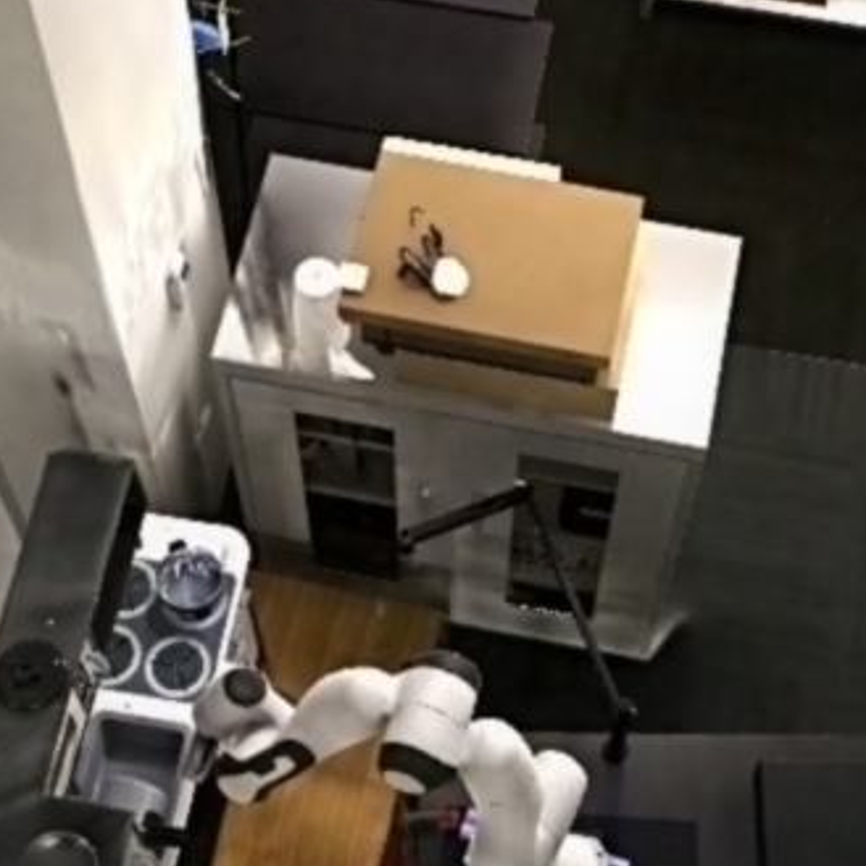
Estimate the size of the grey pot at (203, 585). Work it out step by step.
Actual span ≈ 13.3 cm
Edges: (158, 567), (223, 597)
Span in pixels = sqrt((223 - 158)^2 + (597 - 567)^2) = 72 px
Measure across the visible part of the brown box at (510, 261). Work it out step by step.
Actual span ≈ 46.8 cm
Edges: (358, 232), (626, 283)
Span in pixels = sqrt((626 - 358)^2 + (283 - 232)^2) = 273 px
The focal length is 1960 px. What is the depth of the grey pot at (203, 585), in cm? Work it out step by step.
Distance = focal length * actual span / span in pixels = 1960 * 13.3 / 72 = 362.1 cm
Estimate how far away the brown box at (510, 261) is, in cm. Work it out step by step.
Distance = focal length * actual span / span in pixels = 1960 * 46.8 / 273 = 336.0 cm
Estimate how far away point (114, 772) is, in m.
3.510
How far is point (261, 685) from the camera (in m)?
3.118
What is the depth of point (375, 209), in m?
3.387
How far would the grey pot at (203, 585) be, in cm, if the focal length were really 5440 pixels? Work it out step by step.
Distance = focal length * actual span / span in pixels = 5440 * 13.3 / 72 = 1004.9 cm
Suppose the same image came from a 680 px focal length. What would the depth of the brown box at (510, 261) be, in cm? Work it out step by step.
Distance = focal length * actual span / span in pixels = 680 * 46.8 / 273 = 116.6 cm
